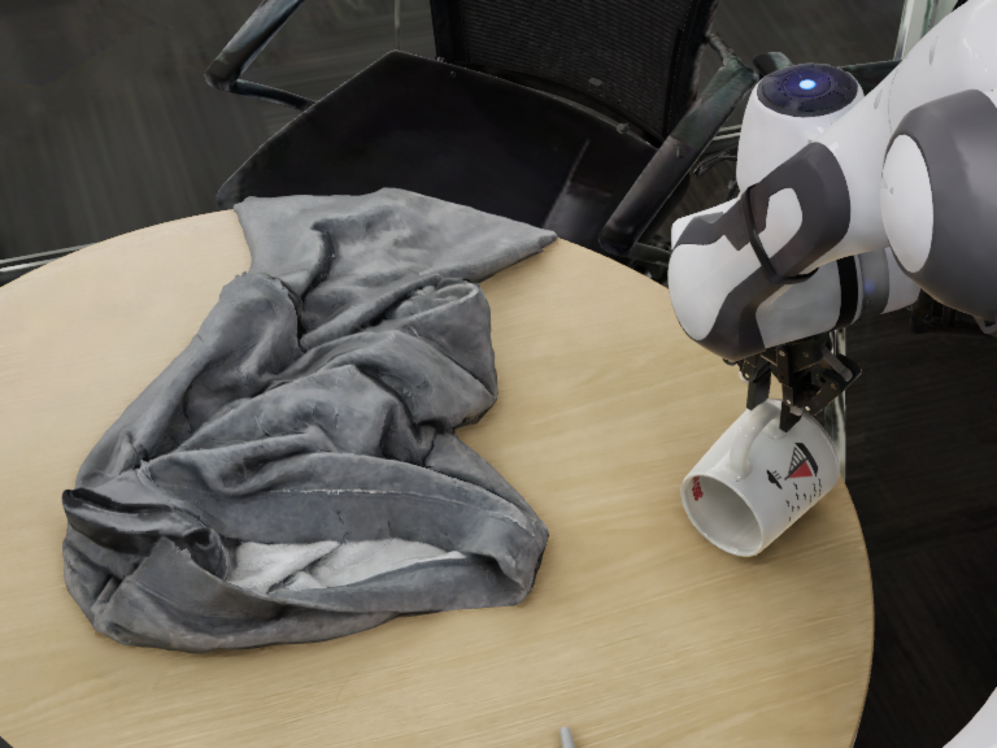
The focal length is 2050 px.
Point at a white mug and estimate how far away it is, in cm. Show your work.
Position in the image: (761, 470)
Edge pixels: (703, 535), (817, 420)
Span in pixels = √((817 - 703)² + (535 - 420)²) = 162 px
True span ≈ 13.7 cm
Depth = focal length × true span / span in pixels = 2050 × 13.7 / 162 = 173.4 cm
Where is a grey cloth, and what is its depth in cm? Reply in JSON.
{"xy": [246, 457], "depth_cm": 169.3}
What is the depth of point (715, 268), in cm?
133.1
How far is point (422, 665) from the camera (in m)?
1.639
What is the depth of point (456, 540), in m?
1.711
